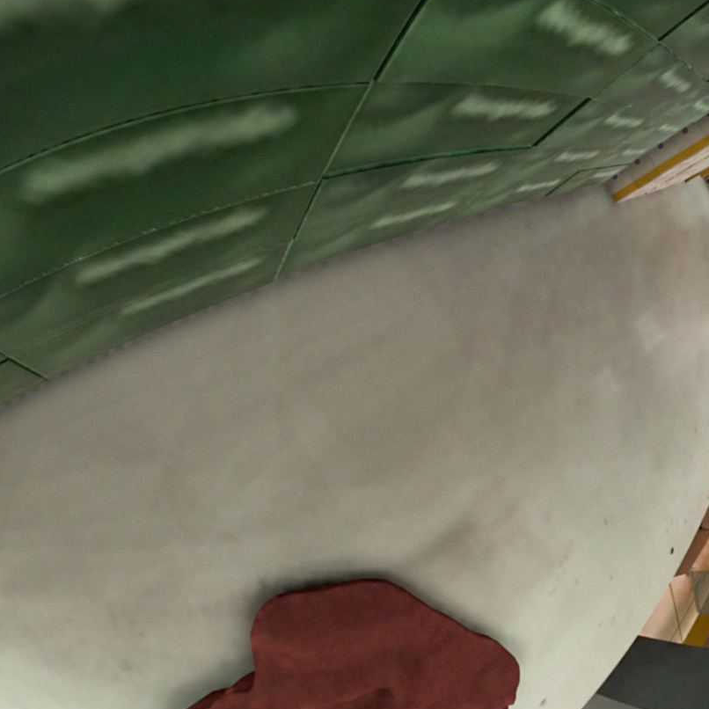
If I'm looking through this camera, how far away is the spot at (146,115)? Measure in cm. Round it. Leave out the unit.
4
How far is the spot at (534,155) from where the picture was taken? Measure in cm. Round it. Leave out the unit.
12
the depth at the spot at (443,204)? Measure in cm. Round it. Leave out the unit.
14
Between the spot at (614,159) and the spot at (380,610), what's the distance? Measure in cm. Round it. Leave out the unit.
25
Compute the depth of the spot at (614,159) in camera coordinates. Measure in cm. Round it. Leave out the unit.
18
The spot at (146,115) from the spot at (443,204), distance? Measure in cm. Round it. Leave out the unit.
12
